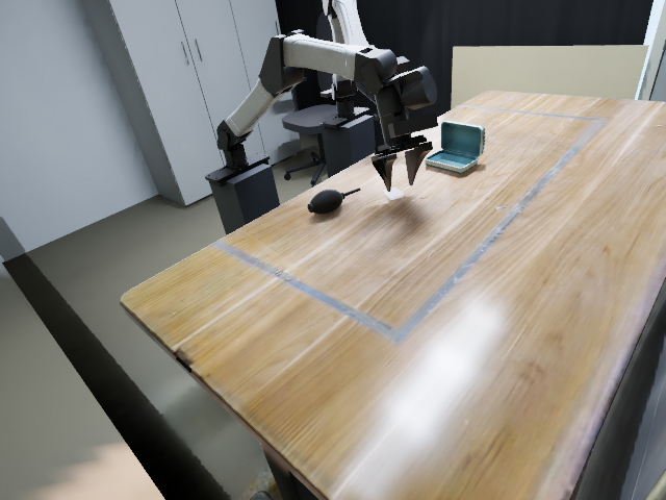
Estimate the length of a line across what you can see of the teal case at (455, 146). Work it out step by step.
Real span ≈ 12.6 cm
Edges: (449, 171), (462, 123)
Span in the image = √((462 − 449)² + (171 − 123)²) = 50 px
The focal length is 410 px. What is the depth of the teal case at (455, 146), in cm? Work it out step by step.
Distance = focal length × real span ÷ span in the image = 410 × 12.6 ÷ 50 = 103.3 cm
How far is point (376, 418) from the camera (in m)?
0.491
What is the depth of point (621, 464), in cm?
51.3
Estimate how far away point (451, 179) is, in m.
0.990
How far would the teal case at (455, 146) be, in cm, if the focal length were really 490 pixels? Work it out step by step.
Distance = focal length × real span ÷ span in the image = 490 × 12.6 ÷ 50 = 123.5 cm
